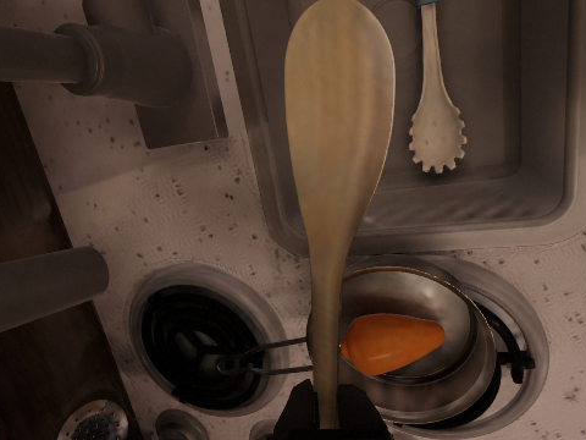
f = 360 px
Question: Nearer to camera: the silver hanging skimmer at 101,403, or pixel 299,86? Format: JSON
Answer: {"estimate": "pixel 299,86"}

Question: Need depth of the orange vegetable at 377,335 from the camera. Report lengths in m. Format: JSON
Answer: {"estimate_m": 0.190}

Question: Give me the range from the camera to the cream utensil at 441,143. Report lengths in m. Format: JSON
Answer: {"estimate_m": 0.252}

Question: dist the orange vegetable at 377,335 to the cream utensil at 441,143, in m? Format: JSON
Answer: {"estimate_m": 0.144}

